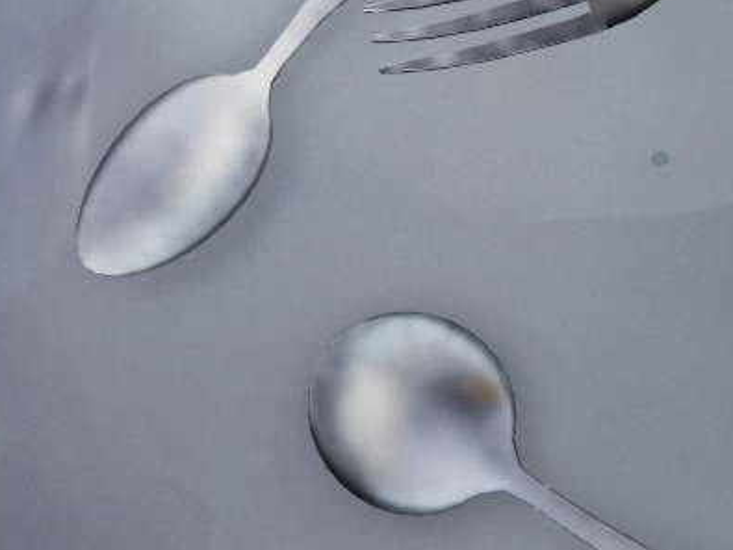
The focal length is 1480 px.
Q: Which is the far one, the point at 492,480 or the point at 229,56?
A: point at 229,56
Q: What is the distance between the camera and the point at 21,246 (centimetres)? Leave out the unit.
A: 38.2
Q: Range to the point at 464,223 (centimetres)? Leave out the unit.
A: 35.1
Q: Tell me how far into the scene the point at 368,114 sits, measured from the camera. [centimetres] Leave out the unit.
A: 36.8
